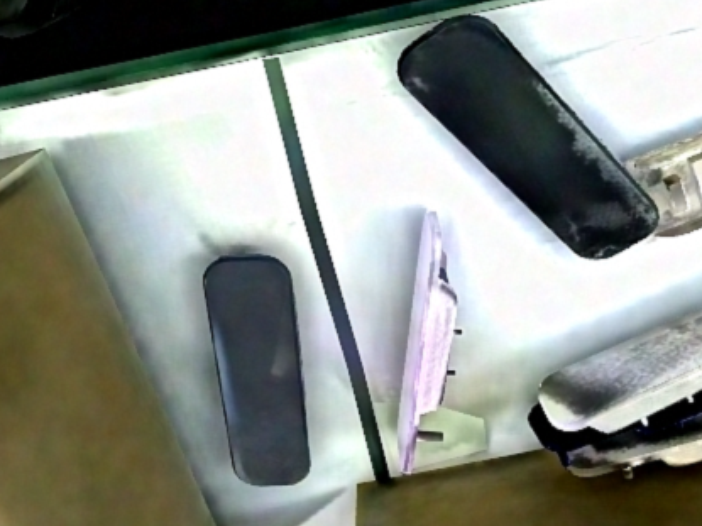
How wide is the black casing at [597, 205], for grasping purposes? No need to be exact. -> It's about 3 cm across.
Tell me the distance from the viewpoint to the pink casing at [433, 320]. No need to be exact. -> It's 25 cm away.
